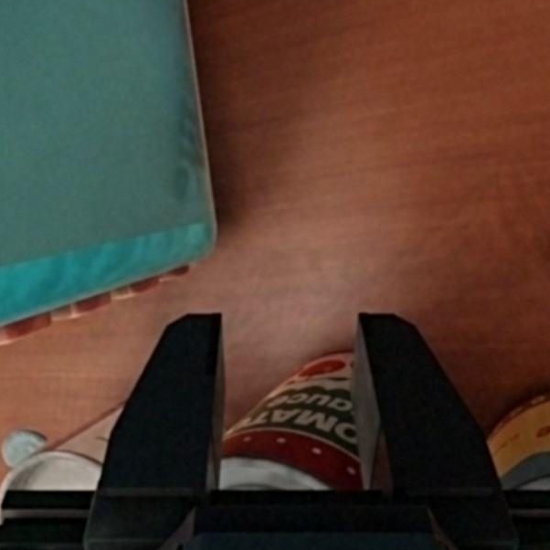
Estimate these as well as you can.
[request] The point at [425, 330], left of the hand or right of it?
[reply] Right
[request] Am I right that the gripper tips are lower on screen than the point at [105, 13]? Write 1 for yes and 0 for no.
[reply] 1
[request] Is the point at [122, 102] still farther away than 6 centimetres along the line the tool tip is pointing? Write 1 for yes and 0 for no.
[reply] 0
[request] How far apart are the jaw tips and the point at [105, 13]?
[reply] About 8.5 centimetres
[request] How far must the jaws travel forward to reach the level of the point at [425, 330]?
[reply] About 4.4 centimetres
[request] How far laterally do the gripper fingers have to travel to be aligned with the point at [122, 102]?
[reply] Left by 3.8 centimetres
